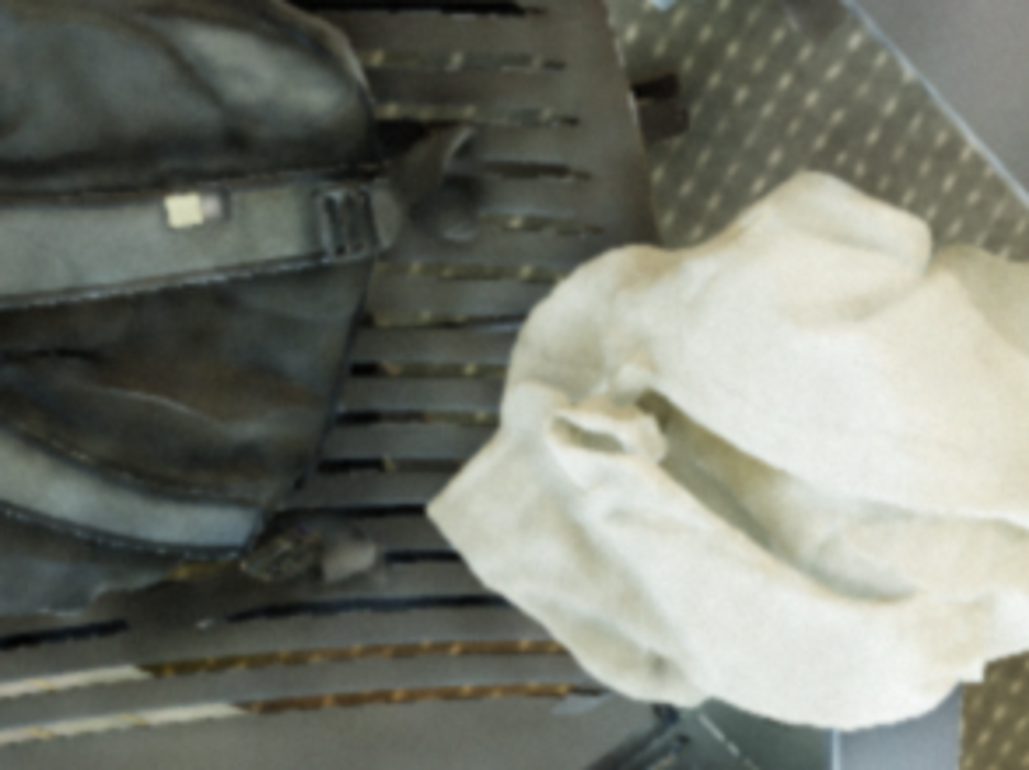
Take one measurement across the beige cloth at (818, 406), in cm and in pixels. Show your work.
Actual span ≈ 20.1 cm
Opposite edges: (702, 703), (895, 209)
Span in the image = √((895 - 702)² + (703 - 209)²) = 530 px
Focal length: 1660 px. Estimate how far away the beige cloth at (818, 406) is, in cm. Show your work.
Distance from the camera = focal length × actual span / span in the image = 1660 × 20.1 / 530 = 63.0 cm
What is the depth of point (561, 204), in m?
0.793
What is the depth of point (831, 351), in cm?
57.8
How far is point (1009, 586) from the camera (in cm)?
63.6
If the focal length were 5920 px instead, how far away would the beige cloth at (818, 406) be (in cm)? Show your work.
Distance from the camera = focal length × actual span / span in the image = 5920 × 20.1 / 530 = 224.5 cm
